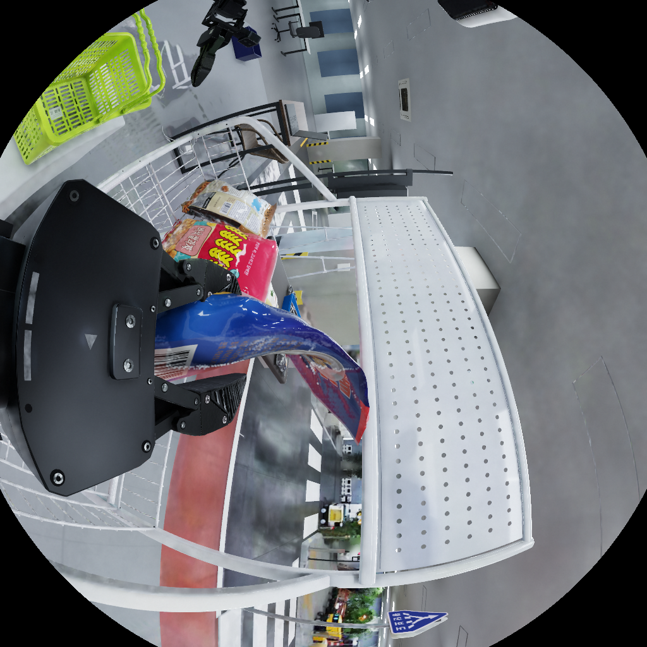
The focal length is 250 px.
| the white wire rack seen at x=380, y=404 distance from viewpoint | 26.3 cm. |
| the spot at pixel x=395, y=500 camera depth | 19.8 cm. |
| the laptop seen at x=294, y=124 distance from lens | 144.2 cm. |
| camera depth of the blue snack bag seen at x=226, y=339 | 13.2 cm. |
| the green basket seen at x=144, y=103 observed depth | 33.1 cm. |
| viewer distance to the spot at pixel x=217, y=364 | 15.8 cm. |
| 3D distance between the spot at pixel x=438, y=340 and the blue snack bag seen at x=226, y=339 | 26.5 cm. |
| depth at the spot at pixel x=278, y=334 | 14.0 cm. |
